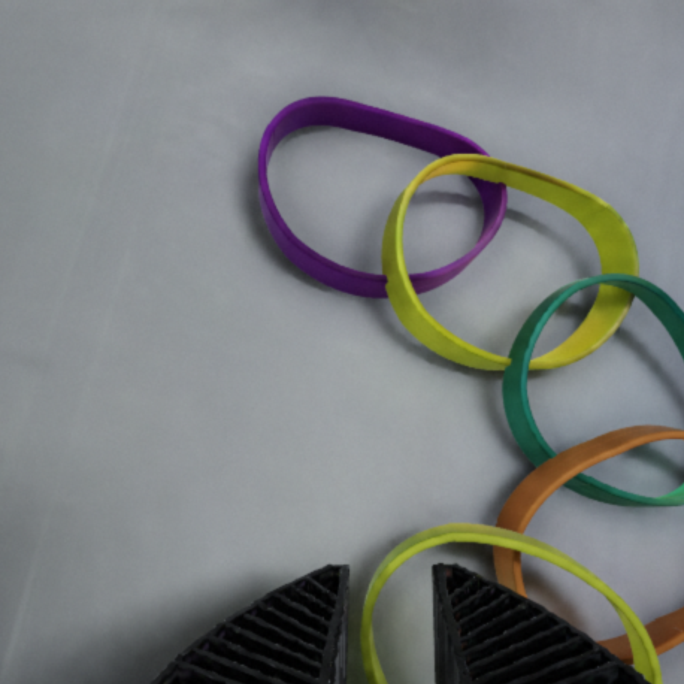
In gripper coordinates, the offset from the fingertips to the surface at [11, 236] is 9.4 cm to the left, 7.7 cm up and 4.8 cm forward.
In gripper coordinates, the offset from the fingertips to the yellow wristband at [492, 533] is 2.3 cm to the right, 1.0 cm up and 2.1 cm forward.
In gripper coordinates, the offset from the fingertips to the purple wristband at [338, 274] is 1.3 cm to the left, 6.7 cm up and 5.5 cm forward.
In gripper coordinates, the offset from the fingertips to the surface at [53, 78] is 9.2 cm to the left, 12.1 cm up and 7.2 cm forward.
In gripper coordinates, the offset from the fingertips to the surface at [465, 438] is 2.2 cm to the right, 2.2 cm up and 5.7 cm forward.
